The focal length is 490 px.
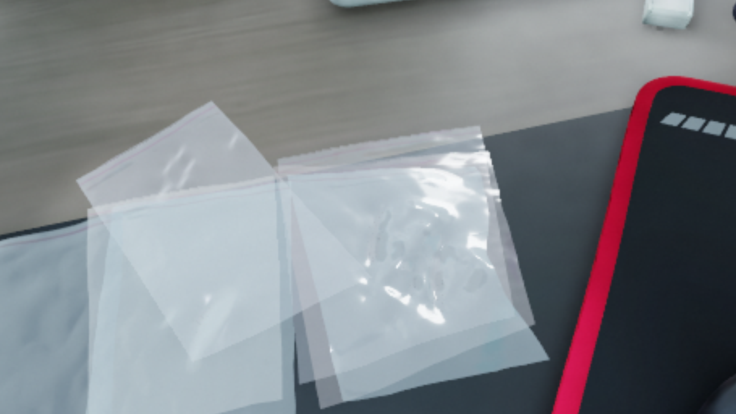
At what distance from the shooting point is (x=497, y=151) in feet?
0.71

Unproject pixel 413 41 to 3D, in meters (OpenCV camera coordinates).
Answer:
(0.021, -0.083, 0.264)

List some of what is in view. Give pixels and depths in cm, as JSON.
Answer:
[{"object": "empty zip bag", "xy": [204, 254], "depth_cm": 17.8}]

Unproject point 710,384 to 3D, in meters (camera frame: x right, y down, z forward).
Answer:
(0.104, 0.056, 0.150)

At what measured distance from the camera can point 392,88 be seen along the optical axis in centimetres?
24.3

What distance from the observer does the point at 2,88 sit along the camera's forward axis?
0.842 ft

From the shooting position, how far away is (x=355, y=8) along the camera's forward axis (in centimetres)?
28.4

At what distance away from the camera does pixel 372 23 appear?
0.28 metres

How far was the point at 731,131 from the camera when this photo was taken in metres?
0.21

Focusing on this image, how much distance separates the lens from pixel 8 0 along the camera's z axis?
1.009 ft

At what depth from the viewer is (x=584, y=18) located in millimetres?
269

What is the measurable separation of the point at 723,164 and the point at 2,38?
37.1 cm
